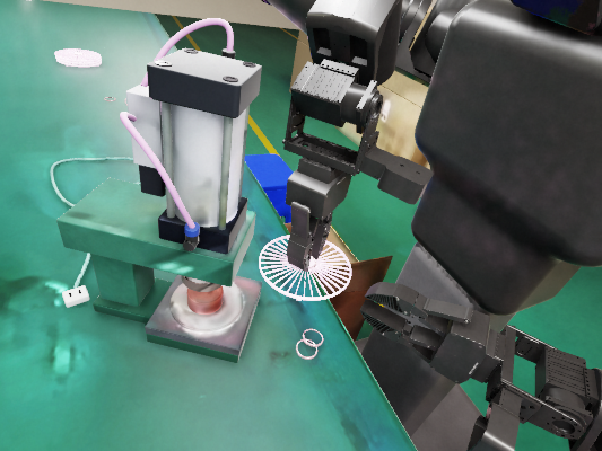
1. Give me the depth of the pink fan grille at column 316, row 263. Measure in millimeters. Reply in plain English.
The depth at the pink fan grille at column 316, row 263 is 541 millimeters.
2. Give me the depth of the press machine at column 197, row 139. Measure in millimeters. Reply in plain English.
The depth at the press machine at column 197, row 139 is 316 millimeters.
3. Give me the depth of the white power socket at column 73, row 299. Measure in millimeters. Reply in plain English.
The depth at the white power socket at column 73, row 299 is 497 millimeters.
4. Give me the depth of the surface at column 372, row 67. Measure in millimeters. Reply in plain English.
The depth at the surface at column 372, row 67 is 368 millimeters.
5. Give me the depth of the surface at column 355, row 241. Measure in millimeters. Reply in plain English.
The depth at the surface at column 355, row 241 is 1977 millimeters.
6. Give me the depth of the surface at column 576, row 319. Measure in millimeters. Reply in plain English.
The depth at the surface at column 576, row 319 is 1794 millimeters.
